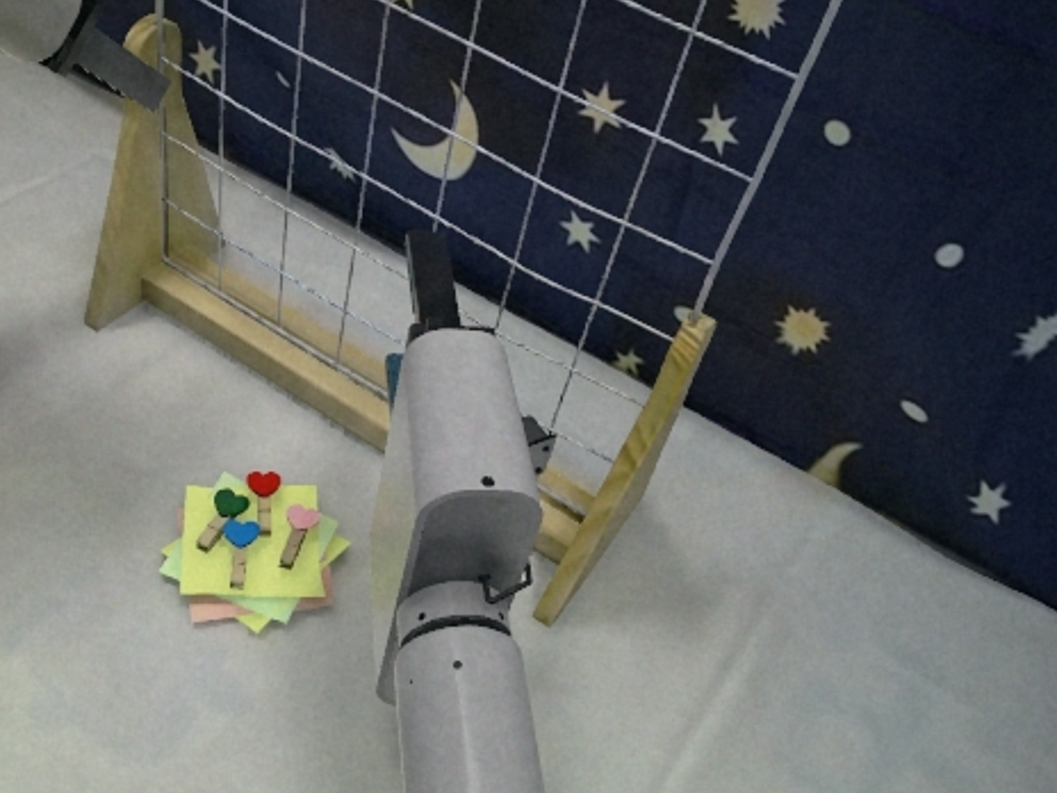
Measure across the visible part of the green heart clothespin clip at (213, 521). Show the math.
True size ≈ 3.7 cm
Endpoints: (196, 541), (238, 494)
Size in the image = √((238 - 196)² + (541 - 494)²) = 63 px
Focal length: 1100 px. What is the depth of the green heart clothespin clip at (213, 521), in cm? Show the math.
Depth = focal length × true size / size in the image = 1100 × 3.7 / 63 = 64.6 cm
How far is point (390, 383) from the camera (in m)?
0.596
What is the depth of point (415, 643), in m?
0.426
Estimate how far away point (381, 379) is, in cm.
71.5
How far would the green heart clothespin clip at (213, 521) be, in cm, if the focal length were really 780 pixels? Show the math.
Depth = focal length × true size / size in the image = 780 × 3.7 / 63 = 45.8 cm
